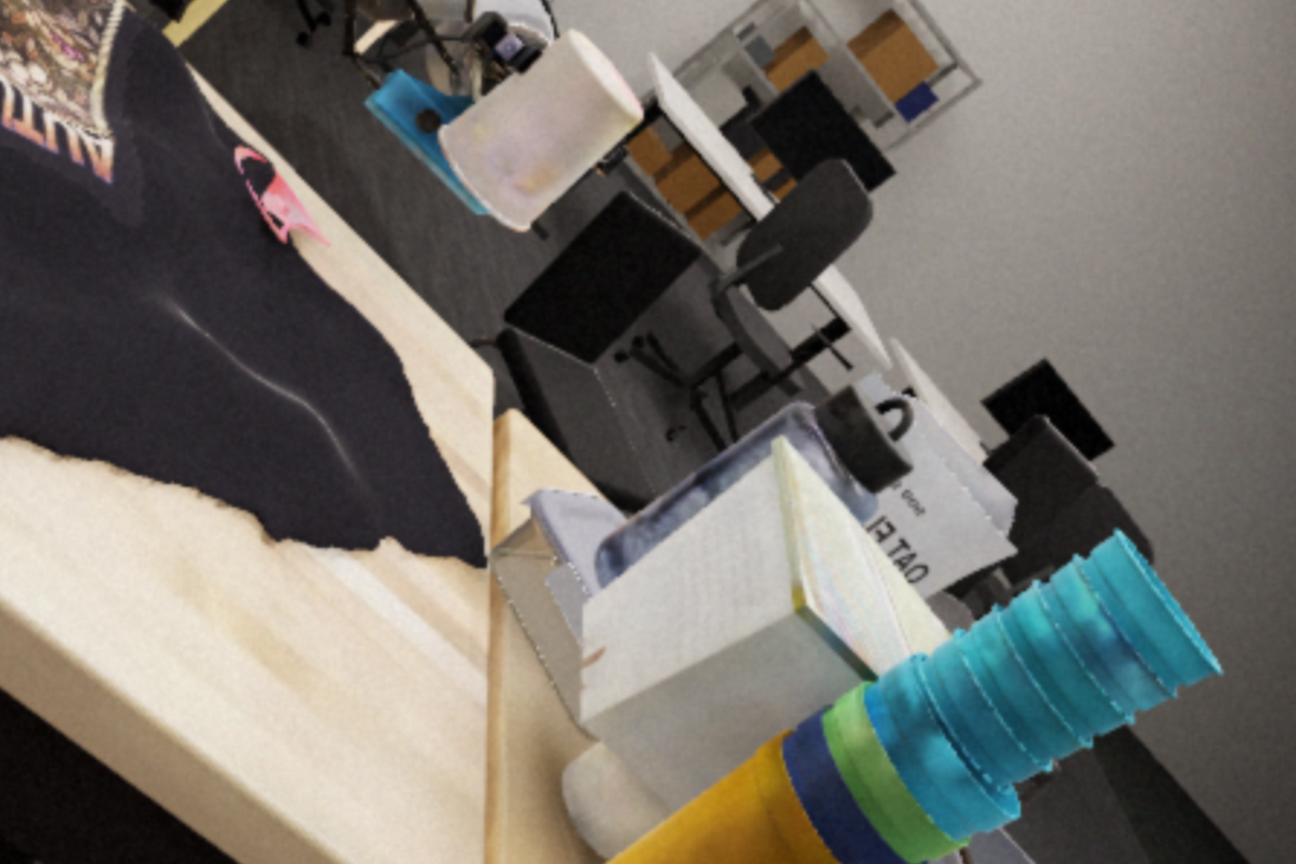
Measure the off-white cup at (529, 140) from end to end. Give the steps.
True size ≈ 13.6 cm
Opposite edges: (469, 191), (615, 69)
Size in pixels = √((615 − 469)² + (191 − 69)²) = 190 px
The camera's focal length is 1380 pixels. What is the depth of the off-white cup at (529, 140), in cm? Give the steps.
Depth = focal length × true size / size in pixels = 1380 × 13.6 / 190 = 98.8 cm
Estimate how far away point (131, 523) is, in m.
0.648
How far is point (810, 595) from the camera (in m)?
0.695
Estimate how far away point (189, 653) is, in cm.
62.4
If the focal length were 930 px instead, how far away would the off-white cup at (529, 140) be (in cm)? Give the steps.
Depth = focal length × true size / size in pixels = 930 × 13.6 / 190 = 66.6 cm
